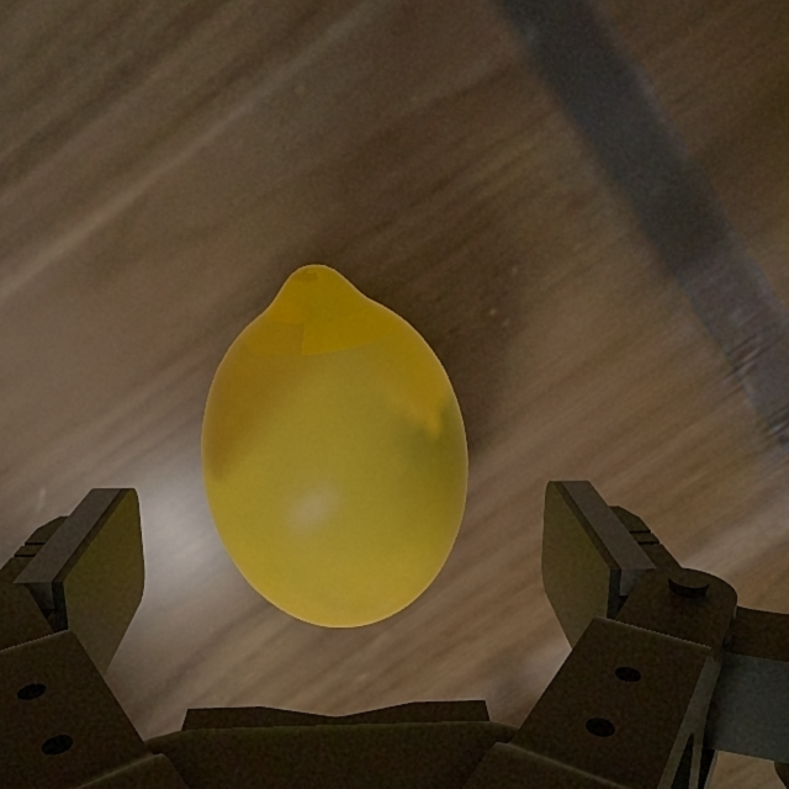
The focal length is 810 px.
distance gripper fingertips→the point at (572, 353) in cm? 8.8 cm
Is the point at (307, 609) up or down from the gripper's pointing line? Down
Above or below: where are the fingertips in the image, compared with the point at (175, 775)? Above
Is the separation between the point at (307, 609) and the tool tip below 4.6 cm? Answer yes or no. Yes
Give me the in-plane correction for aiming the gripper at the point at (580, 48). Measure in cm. 5.6 cm right / 9.2 cm up
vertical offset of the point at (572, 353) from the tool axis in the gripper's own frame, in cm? 1.9 cm up
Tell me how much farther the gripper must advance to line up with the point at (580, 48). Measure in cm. 6.3 cm
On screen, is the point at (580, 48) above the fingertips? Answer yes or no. Yes
